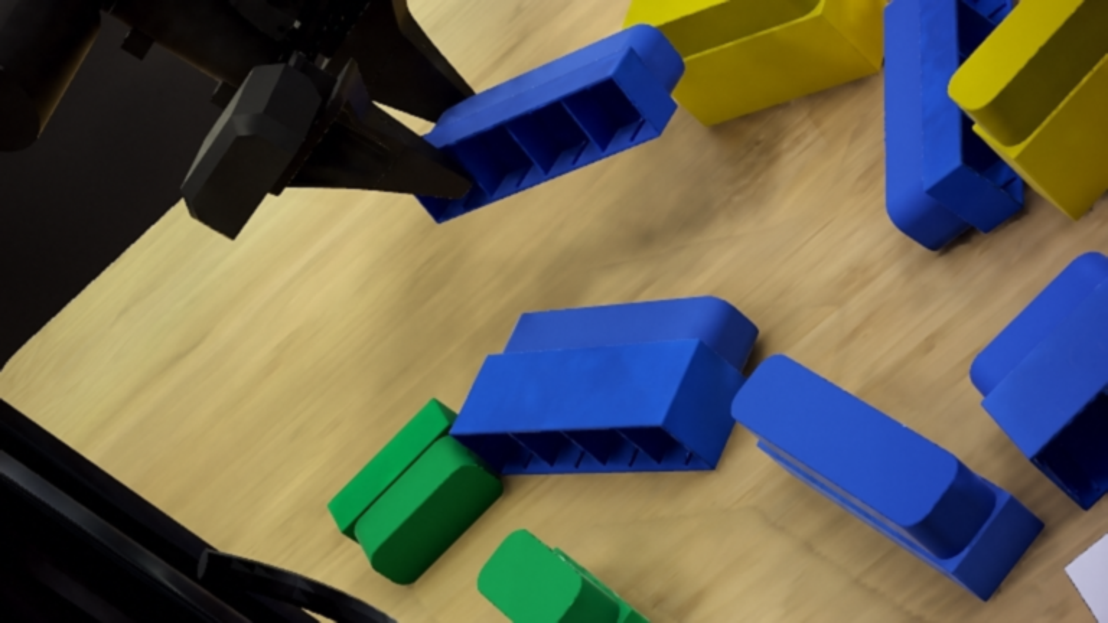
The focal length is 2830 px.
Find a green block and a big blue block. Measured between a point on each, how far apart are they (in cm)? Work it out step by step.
Green block: pixel (401, 480), depth ≈ 112.3 cm
Big blue block: pixel (642, 377), depth ≈ 104.2 cm
Difference in the image plane ≈ 10.3 cm
Depth difference = 112.3 - 104.2 = 8.1 cm
Distance = sqrt(difference in the image plane^2 + depth difference^2) = sqrt(10.3^2 + 8.1^2) = 13.1 cm
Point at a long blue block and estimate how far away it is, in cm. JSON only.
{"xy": [623, 95], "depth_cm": 110.1}
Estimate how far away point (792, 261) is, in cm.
107.5
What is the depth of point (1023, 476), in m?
0.916
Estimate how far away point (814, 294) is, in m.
1.053
